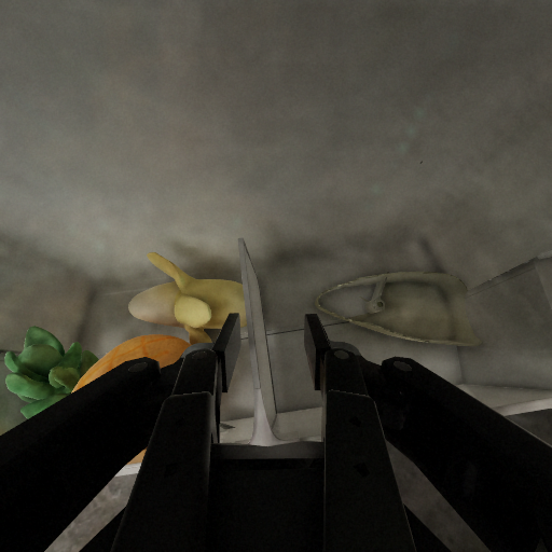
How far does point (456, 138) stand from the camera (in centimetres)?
14.6

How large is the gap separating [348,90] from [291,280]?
0.17m

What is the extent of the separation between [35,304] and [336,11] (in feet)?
1.04

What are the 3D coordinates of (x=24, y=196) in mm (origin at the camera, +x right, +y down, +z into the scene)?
(-176, -56, 140)

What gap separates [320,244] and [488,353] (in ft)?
0.58

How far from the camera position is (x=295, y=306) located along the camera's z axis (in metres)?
0.23

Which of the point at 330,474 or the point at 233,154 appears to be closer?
the point at 330,474

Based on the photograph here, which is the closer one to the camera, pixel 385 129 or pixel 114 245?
pixel 385 129

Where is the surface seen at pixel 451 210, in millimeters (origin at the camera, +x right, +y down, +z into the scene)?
(178, -66, 203)

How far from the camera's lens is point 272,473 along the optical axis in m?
0.04

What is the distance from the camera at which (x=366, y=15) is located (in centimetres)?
8.8

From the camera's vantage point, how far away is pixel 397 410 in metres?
0.07

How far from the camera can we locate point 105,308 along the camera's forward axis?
24.3 centimetres

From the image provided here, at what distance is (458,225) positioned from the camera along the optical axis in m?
0.20

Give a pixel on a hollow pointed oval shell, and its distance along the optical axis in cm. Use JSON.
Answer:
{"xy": [419, 311], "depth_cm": 21.4}

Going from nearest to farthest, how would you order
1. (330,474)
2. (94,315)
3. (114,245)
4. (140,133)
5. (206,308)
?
(330,474), (140,133), (206,308), (114,245), (94,315)

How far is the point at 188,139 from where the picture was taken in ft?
0.40

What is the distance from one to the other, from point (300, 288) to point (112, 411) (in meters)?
0.19
